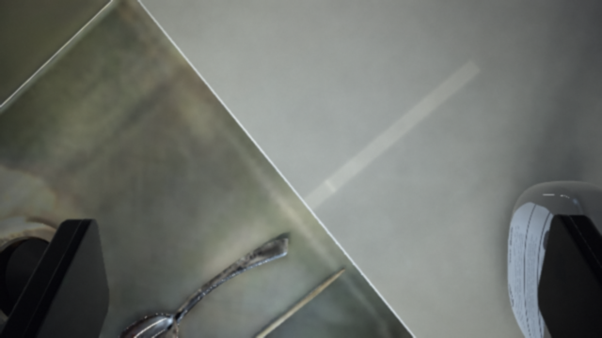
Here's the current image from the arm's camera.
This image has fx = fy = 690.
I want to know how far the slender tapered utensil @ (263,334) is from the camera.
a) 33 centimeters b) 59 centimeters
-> b
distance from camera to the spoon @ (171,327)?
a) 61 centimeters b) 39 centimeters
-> a
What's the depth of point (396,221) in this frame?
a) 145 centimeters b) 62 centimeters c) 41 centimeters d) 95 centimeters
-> c
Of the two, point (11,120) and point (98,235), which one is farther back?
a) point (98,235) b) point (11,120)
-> b
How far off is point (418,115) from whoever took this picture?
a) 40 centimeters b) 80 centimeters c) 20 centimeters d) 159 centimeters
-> a
